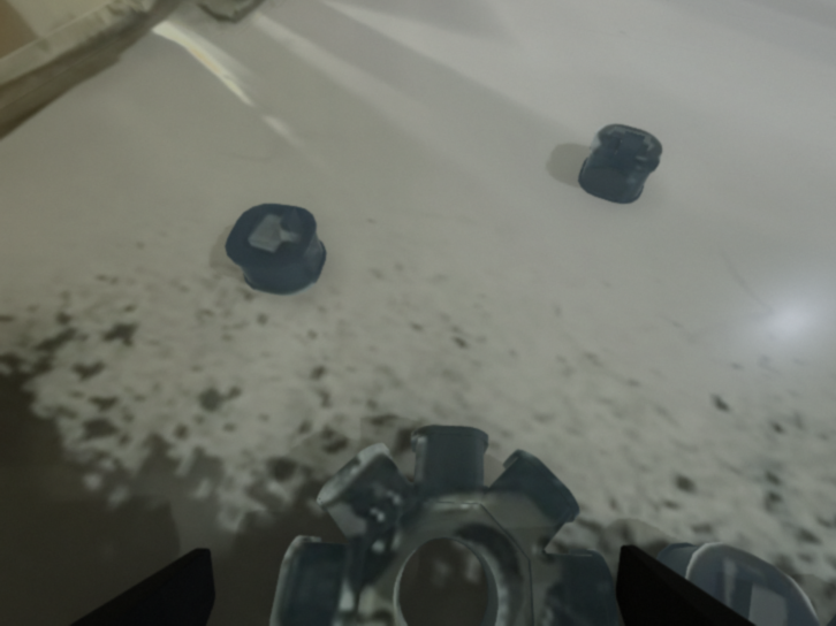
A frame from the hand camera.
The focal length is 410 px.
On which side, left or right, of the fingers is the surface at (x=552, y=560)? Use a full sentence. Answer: Aligning the TCP with the surface at (x=552, y=560) requires a shift to the right.
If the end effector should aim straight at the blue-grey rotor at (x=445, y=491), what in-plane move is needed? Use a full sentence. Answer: The in-plane displacement between the gripper axis and the blue-grey rotor amounts to 0.6 cm to the right and 0.7 cm up.
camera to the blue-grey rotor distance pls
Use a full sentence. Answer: From the lens, the blue-grey rotor is about 10.7 cm away.
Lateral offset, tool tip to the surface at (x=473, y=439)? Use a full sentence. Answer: The lateral shift required before the jaws line up with the surface at (x=473, y=439) is 1.5 cm to the right.
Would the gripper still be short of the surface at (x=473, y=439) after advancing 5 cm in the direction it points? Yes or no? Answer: no
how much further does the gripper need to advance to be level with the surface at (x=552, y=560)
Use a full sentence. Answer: The approach-axis offset between the TCP and the surface at (x=552, y=560) is 0.6 cm.
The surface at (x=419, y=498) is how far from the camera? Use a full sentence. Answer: By my estimate, the surface at (x=419, y=498) is 10.6 cm from the camera.
